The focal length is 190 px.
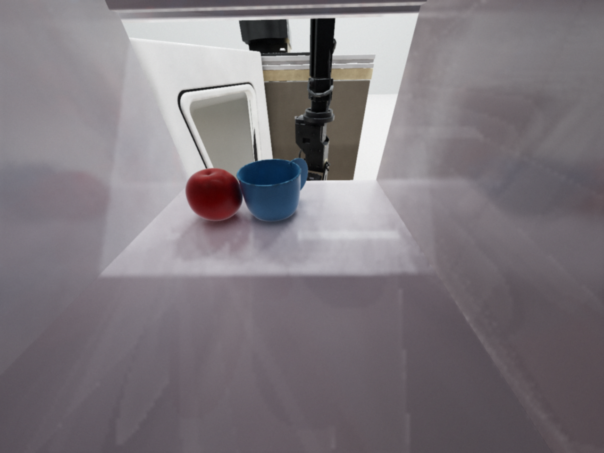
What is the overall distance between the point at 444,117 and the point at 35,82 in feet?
0.776

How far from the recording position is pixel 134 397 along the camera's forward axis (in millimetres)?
83

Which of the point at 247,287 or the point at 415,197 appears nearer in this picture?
the point at 247,287

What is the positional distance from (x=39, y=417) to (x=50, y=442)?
0.044 feet

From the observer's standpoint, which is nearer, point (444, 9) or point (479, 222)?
point (479, 222)

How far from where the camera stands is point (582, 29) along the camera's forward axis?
0.201 ft

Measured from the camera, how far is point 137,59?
0.542 feet

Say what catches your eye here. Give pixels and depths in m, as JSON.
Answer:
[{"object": "red fruit", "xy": [216, 193], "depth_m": 0.151}, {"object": "blue cup", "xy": [272, 187], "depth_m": 0.146}]

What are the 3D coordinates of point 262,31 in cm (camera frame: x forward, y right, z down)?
(35.7, -7.5, -36.7)

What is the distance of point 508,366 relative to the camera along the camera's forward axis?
84 millimetres

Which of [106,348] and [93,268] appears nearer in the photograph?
[106,348]

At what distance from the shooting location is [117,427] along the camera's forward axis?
0.248 ft

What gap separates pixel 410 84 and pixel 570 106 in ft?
0.406

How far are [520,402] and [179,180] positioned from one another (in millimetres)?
301

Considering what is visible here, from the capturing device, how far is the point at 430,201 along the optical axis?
13.6 centimetres

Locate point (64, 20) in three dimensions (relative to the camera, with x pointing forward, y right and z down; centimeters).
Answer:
(11.5, -14.4, -12.5)

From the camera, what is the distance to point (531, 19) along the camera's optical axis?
2.94 inches

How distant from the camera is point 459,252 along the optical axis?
0.361ft
